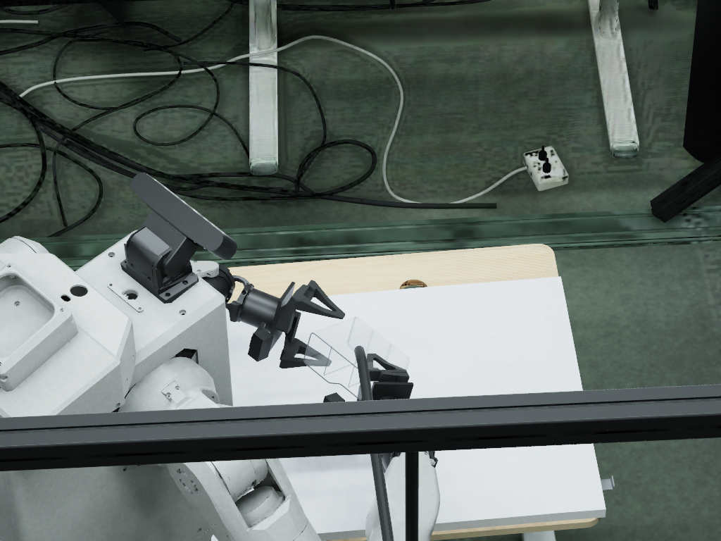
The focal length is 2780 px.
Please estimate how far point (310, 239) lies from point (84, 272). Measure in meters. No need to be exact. 1.9 m
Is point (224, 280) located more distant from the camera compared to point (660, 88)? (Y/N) N
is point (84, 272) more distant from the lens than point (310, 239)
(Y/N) N
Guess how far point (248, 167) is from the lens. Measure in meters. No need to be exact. 5.8 m
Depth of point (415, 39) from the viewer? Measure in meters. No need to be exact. 6.1 m
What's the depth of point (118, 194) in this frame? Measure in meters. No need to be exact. 5.8 m
